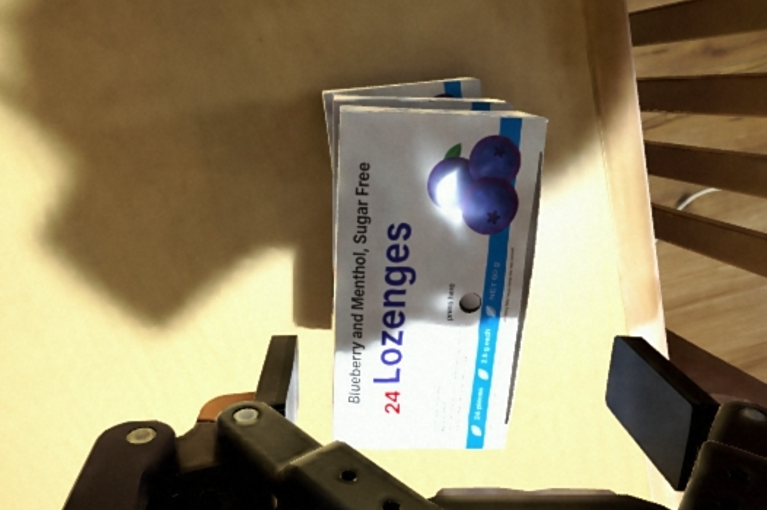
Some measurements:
Query: How far should the end effector advance along its axis to be level with the wooden chair at (683, 16)?
Result: Looks like 21.1 cm.
Query: How far away is the small white box at (422, 328) from the hand's fingertips?
Result: It measures 2.4 cm.
Query: side-to-side offset of point (359, 242) from fingertips
Result: I'd say 2.5 cm to the left.
Query: Would the gripper still be short of point (359, 242) after advancing 1.3 cm in the direction it points? Reply YES or NO.
Result: YES
Query: If the end effector travels 20 cm straight along where it's pointed, does it stop short of point (171, 281)? Reply YES or NO.
Result: NO
